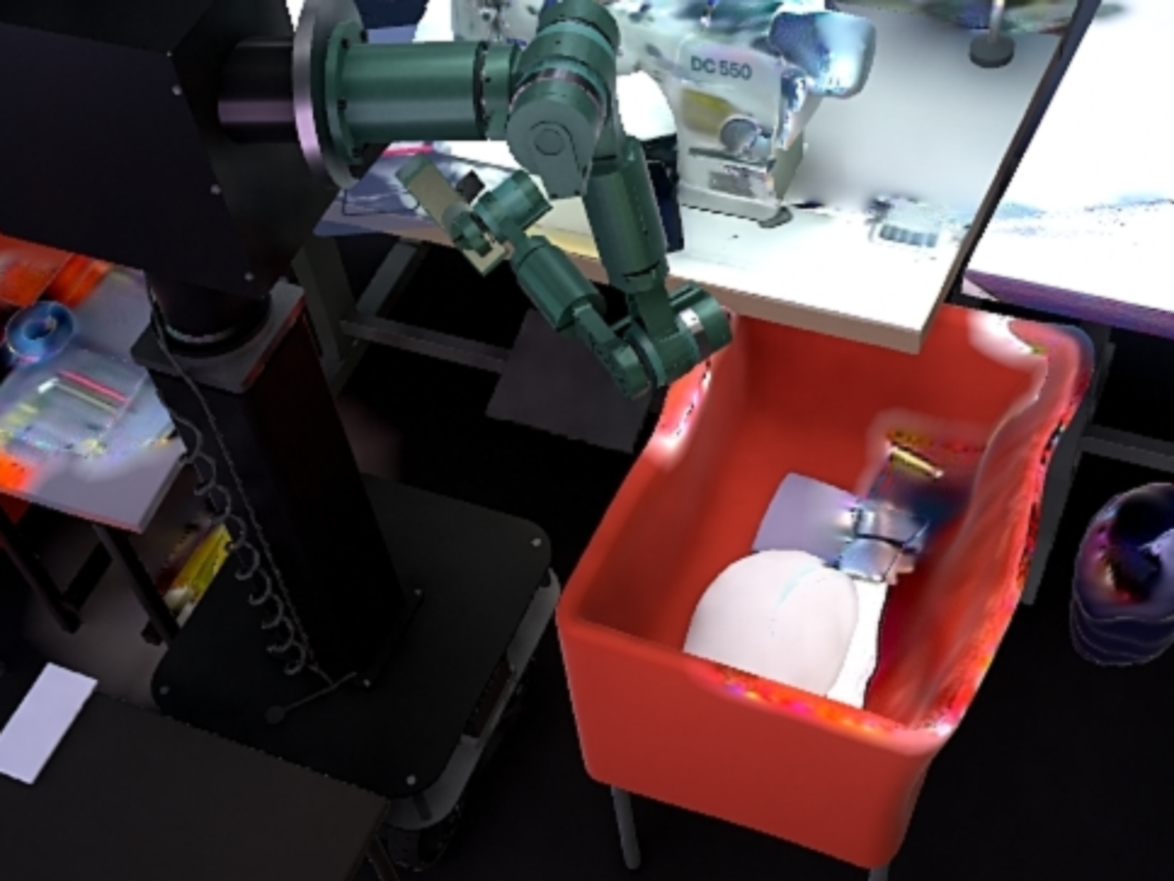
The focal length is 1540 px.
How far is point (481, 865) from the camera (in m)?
2.394
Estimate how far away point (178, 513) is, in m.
2.875
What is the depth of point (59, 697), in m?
2.131
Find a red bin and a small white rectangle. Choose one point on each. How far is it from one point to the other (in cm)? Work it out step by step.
Red bin: at (694, 624), depth: about 195.4 cm
Small white rectangle: at (69, 688), depth: about 213.8 cm
Offset across the image: about 84.8 cm
Depth offset = 213.8 - 195.4 = 18.4 cm
Straight-line distance = sqrt(offset across the image^2 + depth offset^2) = sqrt(84.8^2 + 18.4^2) = 86.8 cm
